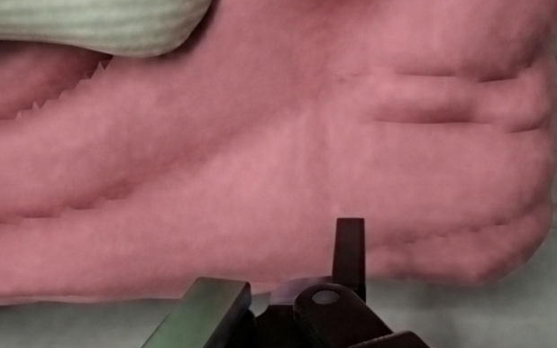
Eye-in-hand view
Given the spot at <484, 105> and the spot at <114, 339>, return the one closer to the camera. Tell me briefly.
Looks like the spot at <484, 105>.
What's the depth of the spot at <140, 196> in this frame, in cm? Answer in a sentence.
The spot at <140, 196> sits about 20.0 cm away.
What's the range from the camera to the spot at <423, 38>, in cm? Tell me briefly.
Roughly 17.5 cm from the viewpoint.
